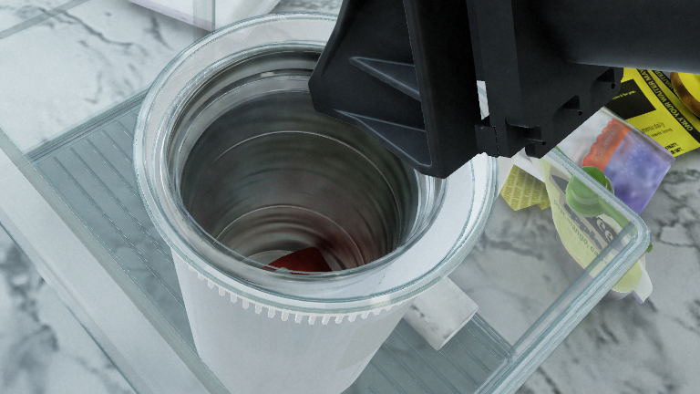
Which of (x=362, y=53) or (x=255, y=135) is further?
(x=255, y=135)

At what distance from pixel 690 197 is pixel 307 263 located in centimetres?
24.6

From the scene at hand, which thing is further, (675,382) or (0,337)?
(675,382)

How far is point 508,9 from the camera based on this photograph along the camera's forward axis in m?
0.167

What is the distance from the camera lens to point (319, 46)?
0.268m

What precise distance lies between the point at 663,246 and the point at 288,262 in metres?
0.220

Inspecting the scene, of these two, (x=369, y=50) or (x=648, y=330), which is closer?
(x=369, y=50)

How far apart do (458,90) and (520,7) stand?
34 mm

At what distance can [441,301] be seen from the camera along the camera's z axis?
13.63 inches

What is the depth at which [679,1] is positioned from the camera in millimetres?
148

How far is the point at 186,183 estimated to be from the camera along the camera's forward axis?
0.842ft

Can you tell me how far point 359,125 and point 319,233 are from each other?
0.358 feet

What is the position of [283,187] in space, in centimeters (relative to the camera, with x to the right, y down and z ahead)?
(-3.0, -0.4, 32.1)

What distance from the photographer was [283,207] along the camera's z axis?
1.091 feet

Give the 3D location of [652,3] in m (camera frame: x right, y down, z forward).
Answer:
(0.064, -0.041, 0.152)

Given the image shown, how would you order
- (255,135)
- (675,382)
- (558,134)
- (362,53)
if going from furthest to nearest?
(675,382), (255,135), (362,53), (558,134)

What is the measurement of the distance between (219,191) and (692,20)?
196 mm

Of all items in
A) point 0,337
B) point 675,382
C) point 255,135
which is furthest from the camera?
point 675,382

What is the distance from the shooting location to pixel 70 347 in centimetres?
32.5

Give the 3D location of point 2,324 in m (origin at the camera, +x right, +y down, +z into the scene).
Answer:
(-0.157, 0.058, 0.326)

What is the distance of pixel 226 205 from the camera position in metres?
0.309

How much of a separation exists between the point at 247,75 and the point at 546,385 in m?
0.209

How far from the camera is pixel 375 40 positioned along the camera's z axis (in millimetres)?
221
